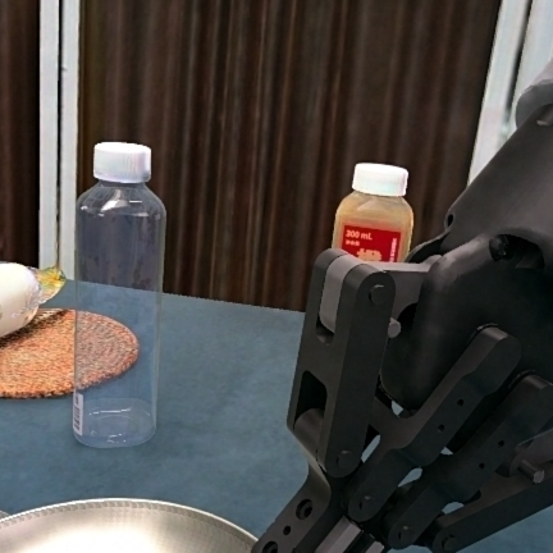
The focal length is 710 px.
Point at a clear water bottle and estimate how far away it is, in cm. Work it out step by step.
Pixel: (118, 321)
Edges: (117, 446), (121, 182)
Apparent span = sqrt((121 - 117)^2 + (446 - 182)^2) = 264 px
Physical span: about 15.6 cm
Depth = focal length * physical span / apparent span = 710 * 15.6 / 264 = 42.0 cm
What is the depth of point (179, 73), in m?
0.764
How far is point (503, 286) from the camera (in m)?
0.204
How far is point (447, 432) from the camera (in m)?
0.203
